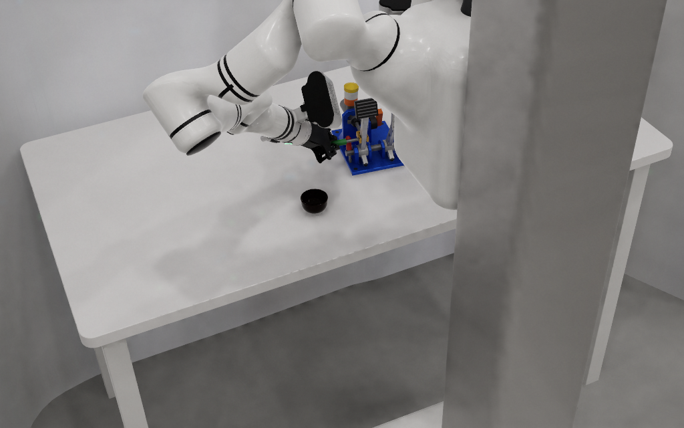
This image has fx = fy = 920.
> Tell me which of the dark round container at 313,201 and the spot at 635,370 is more distant from the lens.
The spot at 635,370
> What's the as-the-crow-flies distance from the spot at 185,213 to the dark round container at 313,201?
Around 0.24 meters
> how far away is the spot at 635,370 from the brake pedal at 361,112
Around 1.13 meters
> Can you estimate how far the spot at 609,403 is from the spot at 439,207?
Around 0.88 meters
> Guess how far the brake pedal at 361,112 is from the lens.
Around 1.70 meters
> distance the spot at 367,297 and the spot at 419,237
Around 0.92 meters
> What's the depth of the spot at 609,403 in this frame?
Around 2.28 meters
> Does the camera see the spot at 367,297 from a shorter distance than the spot at 439,207? (Y/N)
N
